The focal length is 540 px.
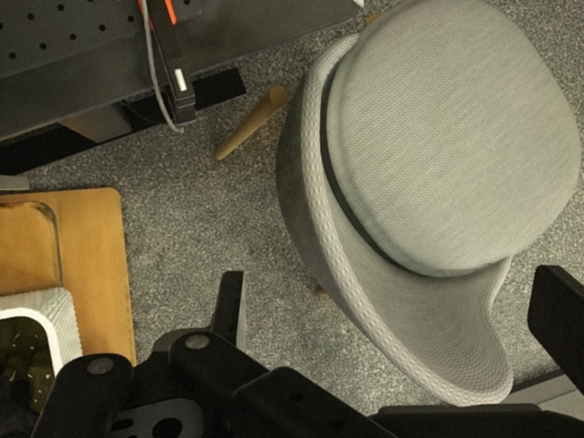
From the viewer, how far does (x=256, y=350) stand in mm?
1321

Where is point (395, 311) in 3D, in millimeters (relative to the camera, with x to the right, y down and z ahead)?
(144, 129, 751)

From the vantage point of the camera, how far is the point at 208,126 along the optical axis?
126.6 cm

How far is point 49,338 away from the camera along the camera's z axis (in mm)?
424

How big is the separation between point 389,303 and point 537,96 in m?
0.433

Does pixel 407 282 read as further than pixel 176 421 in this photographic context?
Yes

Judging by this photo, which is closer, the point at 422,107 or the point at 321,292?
the point at 422,107

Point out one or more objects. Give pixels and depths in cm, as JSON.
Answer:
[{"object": "white basket", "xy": [63, 329], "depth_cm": 48.2}, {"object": "grey chair", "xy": [414, 125], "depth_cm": 81.4}]

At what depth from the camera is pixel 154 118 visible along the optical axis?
1.172 m

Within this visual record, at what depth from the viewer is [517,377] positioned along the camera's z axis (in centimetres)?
147.7

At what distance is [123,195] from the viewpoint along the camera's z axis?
123.6 cm

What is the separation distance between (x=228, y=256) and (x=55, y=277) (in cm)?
73.4

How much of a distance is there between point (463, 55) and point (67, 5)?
1.988 ft

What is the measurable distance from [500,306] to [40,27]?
1331 millimetres

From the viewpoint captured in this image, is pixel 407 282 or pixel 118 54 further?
pixel 407 282

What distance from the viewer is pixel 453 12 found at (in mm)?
841

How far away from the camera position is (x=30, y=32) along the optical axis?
0.444m

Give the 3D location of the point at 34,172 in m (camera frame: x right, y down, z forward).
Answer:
(-0.573, -0.102, 1.194)
